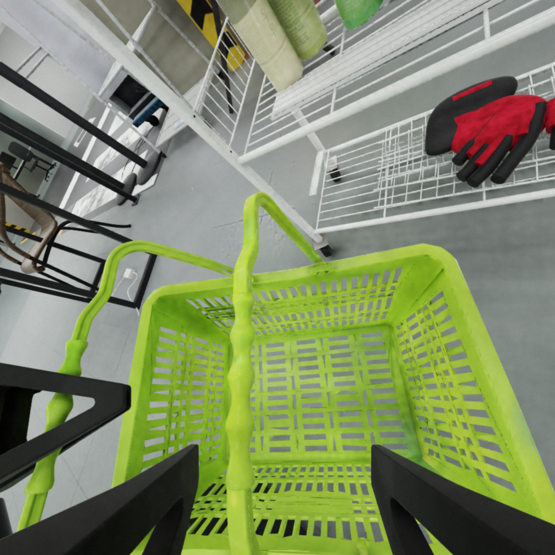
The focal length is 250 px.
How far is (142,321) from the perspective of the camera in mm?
296

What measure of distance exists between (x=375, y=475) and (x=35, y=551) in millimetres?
86

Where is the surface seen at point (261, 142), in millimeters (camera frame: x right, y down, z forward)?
(-74, -601, 1132)

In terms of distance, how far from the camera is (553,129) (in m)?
0.38

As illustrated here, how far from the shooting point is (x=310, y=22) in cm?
36.7

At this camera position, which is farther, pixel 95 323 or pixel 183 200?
pixel 95 323

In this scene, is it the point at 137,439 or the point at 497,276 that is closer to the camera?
the point at 137,439

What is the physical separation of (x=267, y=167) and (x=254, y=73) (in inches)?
31.00

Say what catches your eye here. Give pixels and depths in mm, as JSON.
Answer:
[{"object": "chair", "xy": [30, 263], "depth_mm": 1453}, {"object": "white wire rack", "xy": [325, 247], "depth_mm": 679}, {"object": "bottle", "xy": [250, 16], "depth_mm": 330}, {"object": "green basket", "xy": [425, 265], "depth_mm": 273}]

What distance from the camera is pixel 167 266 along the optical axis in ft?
4.21

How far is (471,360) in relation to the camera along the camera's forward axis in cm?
22.7

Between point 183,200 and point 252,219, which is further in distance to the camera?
point 183,200

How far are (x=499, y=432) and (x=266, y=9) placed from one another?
20.86 inches

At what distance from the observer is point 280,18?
0.36 m

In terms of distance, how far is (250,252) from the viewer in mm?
141

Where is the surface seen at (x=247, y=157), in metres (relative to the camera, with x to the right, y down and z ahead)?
(-0.052, -0.202, 0.427)

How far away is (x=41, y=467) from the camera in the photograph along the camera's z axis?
132mm

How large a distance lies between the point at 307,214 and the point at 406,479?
0.80 m
